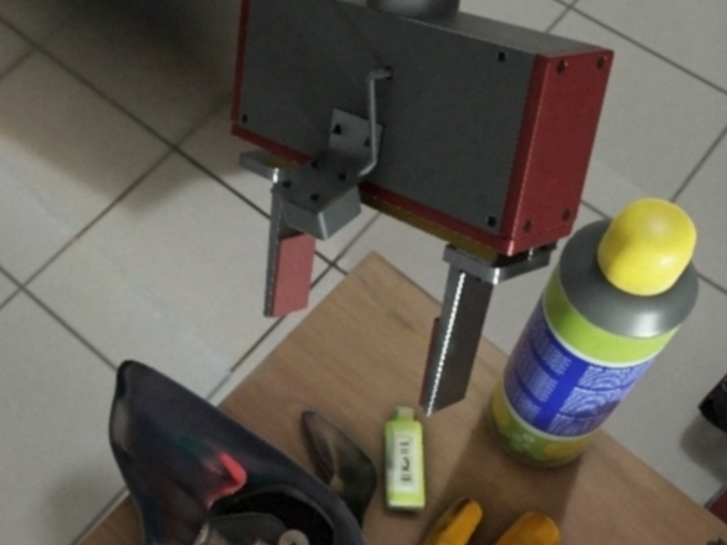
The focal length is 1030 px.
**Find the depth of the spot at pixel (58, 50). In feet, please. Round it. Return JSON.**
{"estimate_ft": 6}

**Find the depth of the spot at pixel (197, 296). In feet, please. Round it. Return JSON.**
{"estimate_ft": 5}

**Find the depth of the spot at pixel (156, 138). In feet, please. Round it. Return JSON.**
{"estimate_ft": 6}

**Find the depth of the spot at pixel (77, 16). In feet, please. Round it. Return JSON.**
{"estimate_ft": 6}

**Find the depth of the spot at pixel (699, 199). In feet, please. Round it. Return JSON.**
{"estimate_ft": 6}

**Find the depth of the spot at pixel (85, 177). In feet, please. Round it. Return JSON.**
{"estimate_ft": 6}

